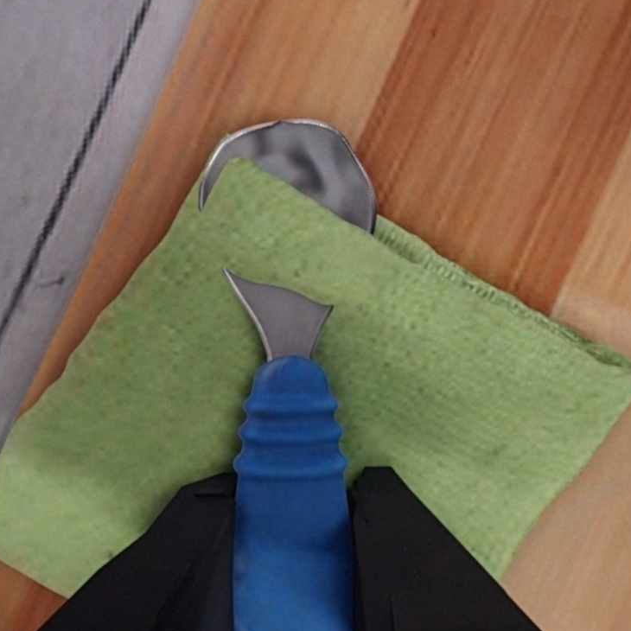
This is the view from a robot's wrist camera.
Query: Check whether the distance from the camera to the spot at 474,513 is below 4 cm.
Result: no
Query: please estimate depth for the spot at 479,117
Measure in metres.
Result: around 0.078 m
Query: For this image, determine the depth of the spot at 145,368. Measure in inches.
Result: around 2.7 in
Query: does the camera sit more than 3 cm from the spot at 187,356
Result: yes
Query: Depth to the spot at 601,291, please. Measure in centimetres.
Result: around 8.3 cm
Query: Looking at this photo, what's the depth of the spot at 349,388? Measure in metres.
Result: around 0.069 m
